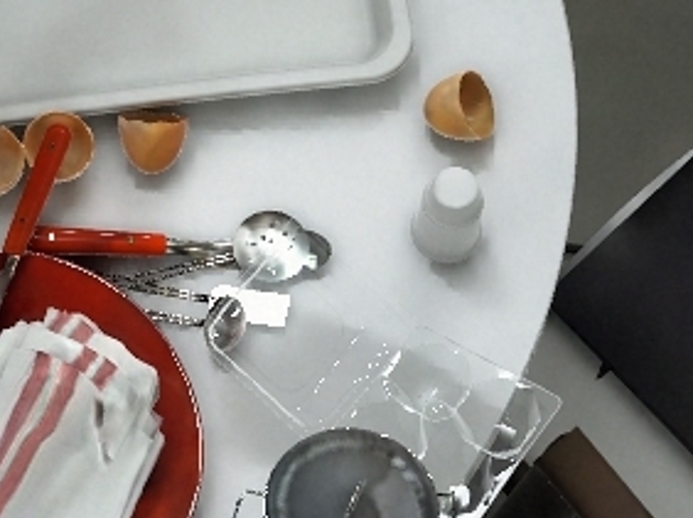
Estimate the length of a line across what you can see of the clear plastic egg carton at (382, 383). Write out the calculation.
True size: about 20.6 cm
Edges: (238, 279), (509, 475)
Size in pixels = sqrt((509 - 238)^2 + (475 - 279)^2) = 334 px
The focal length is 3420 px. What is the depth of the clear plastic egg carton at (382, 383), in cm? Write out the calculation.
Depth = focal length * true size / size in pixels = 3420 * 20.6 / 334 = 210.9 cm
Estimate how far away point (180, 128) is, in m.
2.152
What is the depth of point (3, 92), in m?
2.196
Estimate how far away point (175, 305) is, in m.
2.152
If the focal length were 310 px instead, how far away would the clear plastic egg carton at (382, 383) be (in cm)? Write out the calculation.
Depth = focal length * true size / size in pixels = 310 * 20.6 / 334 = 19.1 cm
